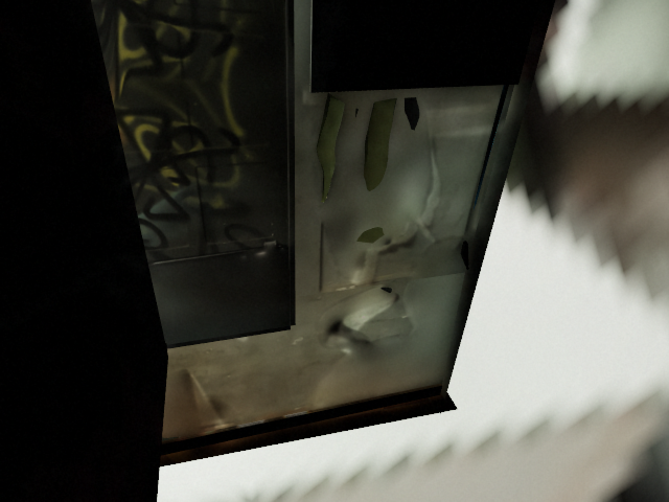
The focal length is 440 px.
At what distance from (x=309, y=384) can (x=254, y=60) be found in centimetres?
120.9

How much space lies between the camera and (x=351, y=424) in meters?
1.805

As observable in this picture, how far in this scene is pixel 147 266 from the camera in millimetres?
1091

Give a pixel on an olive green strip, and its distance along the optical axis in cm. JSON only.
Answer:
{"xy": [378, 117], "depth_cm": 121.9}

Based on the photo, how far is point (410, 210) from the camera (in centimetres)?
143.7

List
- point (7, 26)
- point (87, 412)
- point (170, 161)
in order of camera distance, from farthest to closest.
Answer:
point (170, 161) > point (87, 412) > point (7, 26)

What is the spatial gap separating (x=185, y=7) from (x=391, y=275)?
3.381 feet

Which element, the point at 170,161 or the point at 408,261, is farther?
the point at 408,261

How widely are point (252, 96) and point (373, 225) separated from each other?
1.976 ft

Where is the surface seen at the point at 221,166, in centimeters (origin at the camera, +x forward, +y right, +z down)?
(104.7, -27.2, -20.2)

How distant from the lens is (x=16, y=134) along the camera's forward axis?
44.2cm

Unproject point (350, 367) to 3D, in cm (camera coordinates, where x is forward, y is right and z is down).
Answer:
(172.9, 6.4, 46.2)

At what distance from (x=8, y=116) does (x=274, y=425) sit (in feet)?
5.083

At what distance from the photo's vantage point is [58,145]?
55.5cm

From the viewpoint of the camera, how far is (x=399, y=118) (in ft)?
4.119

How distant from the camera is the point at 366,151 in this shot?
1.273 m

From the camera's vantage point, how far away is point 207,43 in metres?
0.906

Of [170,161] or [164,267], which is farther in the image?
[164,267]
